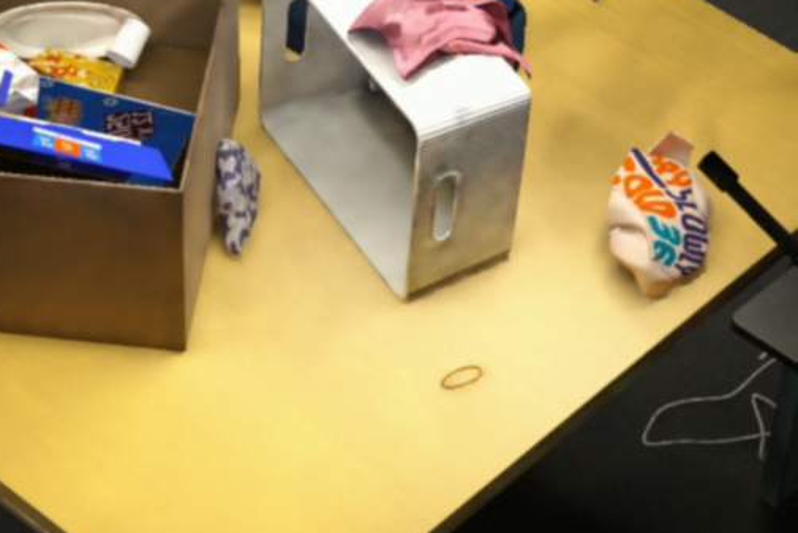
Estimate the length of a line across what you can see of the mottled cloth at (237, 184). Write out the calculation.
Physical size ≈ 13.9 cm
Edges: (237, 142), (237, 252)
Size in the image = 252 - 142 = 110 px
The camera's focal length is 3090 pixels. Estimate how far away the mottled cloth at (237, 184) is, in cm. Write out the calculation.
Distance from the camera = focal length · physical size / size in the image = 3090 · 13.9 / 110 = 390.5 cm
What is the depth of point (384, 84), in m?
3.641
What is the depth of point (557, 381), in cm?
370.1
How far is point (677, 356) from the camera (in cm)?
474.8
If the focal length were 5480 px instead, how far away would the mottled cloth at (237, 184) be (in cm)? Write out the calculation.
Distance from the camera = focal length · physical size / size in the image = 5480 · 13.9 / 110 = 692.5 cm
